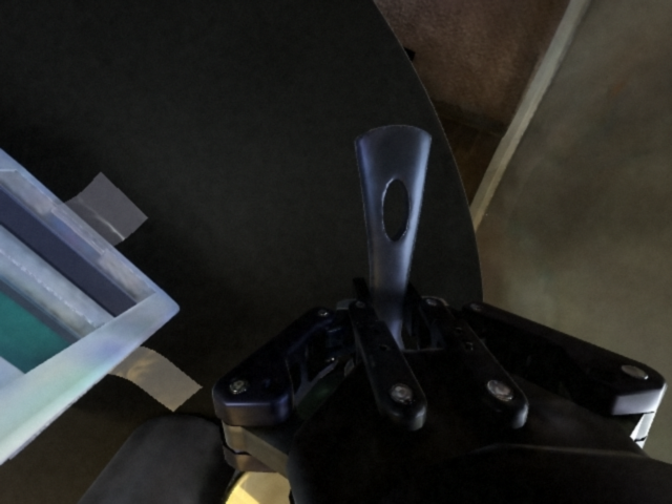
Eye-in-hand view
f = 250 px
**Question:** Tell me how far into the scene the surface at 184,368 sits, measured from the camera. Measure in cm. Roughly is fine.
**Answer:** Roughly 26 centimetres from the viewpoint.

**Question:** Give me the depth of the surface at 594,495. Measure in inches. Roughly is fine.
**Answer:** The surface at 594,495 sits about 1 inch away.

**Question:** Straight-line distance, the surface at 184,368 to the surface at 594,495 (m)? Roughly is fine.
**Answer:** About 0.31 metres.

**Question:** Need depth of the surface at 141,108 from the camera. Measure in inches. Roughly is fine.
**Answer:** Depth: 8 inches.

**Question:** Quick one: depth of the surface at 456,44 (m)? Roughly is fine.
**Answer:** 0.82 metres, roughly.

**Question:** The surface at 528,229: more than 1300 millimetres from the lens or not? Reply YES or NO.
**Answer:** NO

